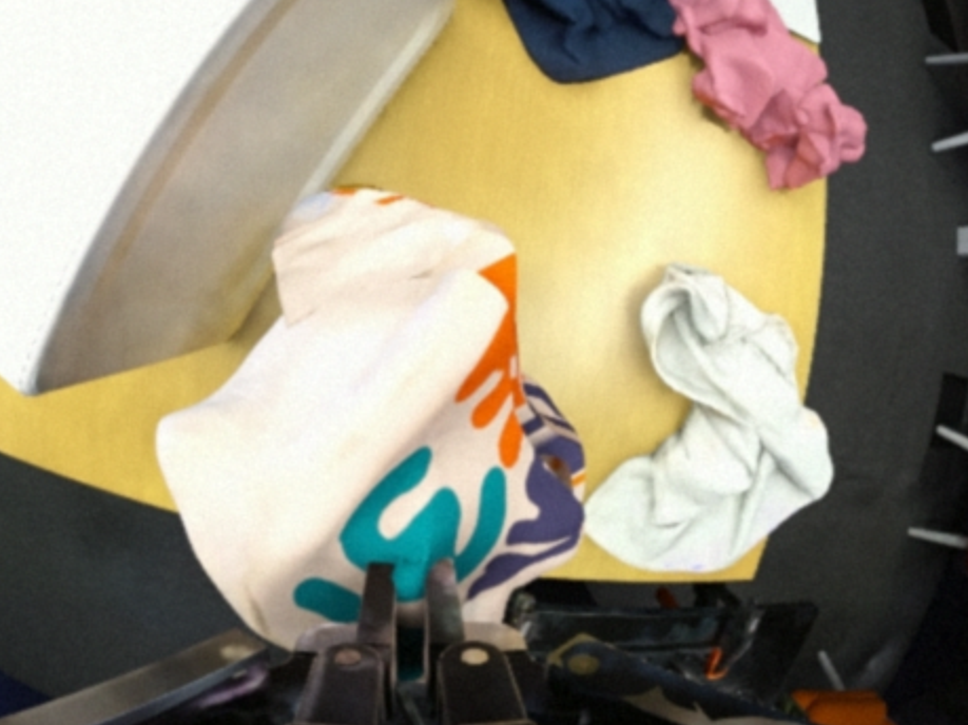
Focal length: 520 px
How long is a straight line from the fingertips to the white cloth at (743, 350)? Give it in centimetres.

40.1 centimetres

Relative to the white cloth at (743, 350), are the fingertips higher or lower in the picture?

lower

